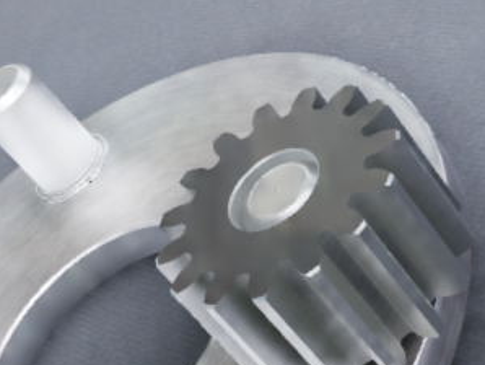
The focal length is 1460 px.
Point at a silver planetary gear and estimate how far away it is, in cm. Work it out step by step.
Position in the image: (314, 310)
Endpoints: (218, 341), (419, 149)
Span in the image = √((419 − 218)² + (341 − 149)²) = 278 px
Real span ≈ 4.2 cm
Distance from the camera = focal length × real span / span in the image = 1460 × 4.2 / 278 = 22.1 cm
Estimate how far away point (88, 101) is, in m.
0.335
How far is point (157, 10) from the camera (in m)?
0.348
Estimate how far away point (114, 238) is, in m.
0.278
